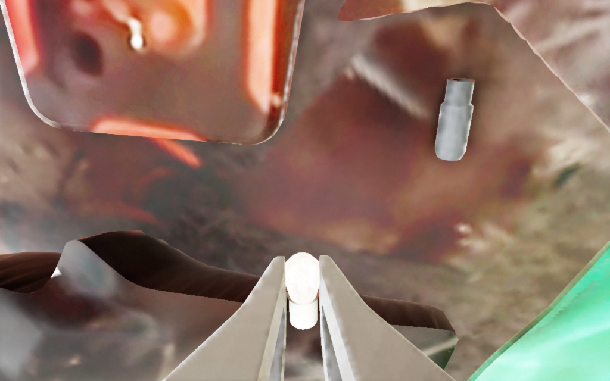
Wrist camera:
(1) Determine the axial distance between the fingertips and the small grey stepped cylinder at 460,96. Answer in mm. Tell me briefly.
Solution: Around 54 millimetres to go.
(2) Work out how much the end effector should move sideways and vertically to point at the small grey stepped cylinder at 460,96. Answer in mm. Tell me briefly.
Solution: 62 millimetres to the right and 39 millimetres up.
